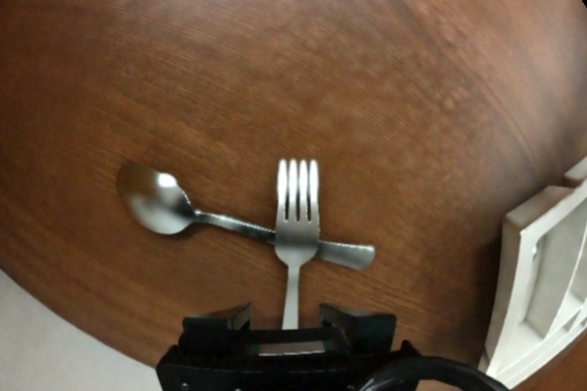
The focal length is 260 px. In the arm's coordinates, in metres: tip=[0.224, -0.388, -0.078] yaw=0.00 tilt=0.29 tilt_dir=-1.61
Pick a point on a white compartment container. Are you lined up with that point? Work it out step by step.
White compartment container: at (538, 328)
Where the gripper would land: (285, 296)
Gap right in the picture ≈ 0.354 m
Gap up in the picture ≈ -0.087 m
Picture right, in the arm's axes = (cos(yaw), sin(yaw)) = (cos(0.00), sin(0.00)) = (1.000, 0.000)
Picture up, in the arm's axes = (-sin(yaw), cos(yaw)) = (0.000, 1.000)
Move = gap right × picture right + gap up × picture up = 0.354 × (1.000, 0.000) + (-0.087) × (0.000, 1.000) = (0.354, -0.087) m
New position = tip + move = (0.224, -0.388) + (0.354, -0.087) = (0.578, -0.475) m
Length of the move = √(0.354² + (-0.087)²) = 0.365 m
Lined up (within 0.02 m)? 0.365 ≥ 0.02, so no
